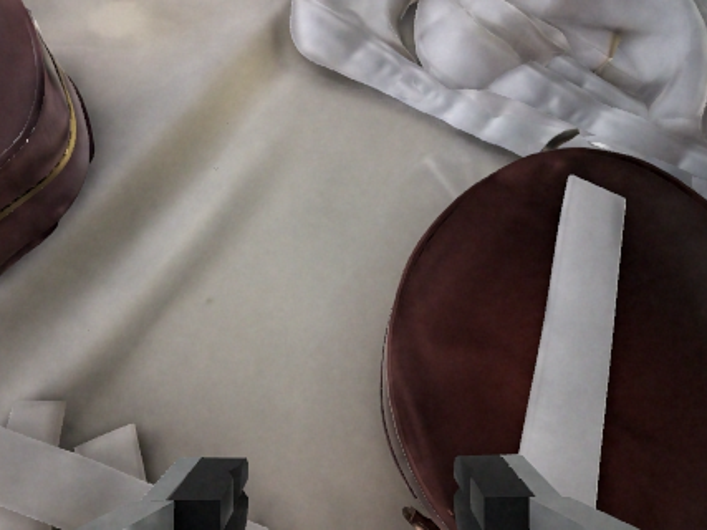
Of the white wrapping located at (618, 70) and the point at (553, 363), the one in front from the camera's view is the point at (553, 363).
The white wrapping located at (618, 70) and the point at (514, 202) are 25.3 cm apart.
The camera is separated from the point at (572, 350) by 14.9 cm.
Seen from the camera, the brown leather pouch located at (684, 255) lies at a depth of 17.7 cm.
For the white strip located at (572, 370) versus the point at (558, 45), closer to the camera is the white strip located at (572, 370).
